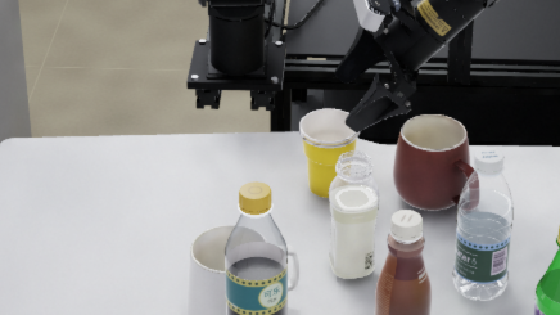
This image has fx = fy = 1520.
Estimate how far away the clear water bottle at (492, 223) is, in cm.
162.9
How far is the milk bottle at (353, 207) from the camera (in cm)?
174.6
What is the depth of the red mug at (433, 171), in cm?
183.7
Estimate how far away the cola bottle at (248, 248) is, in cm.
142.3
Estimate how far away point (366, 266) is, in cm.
168.4
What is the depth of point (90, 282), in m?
1.68
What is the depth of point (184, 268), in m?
1.70
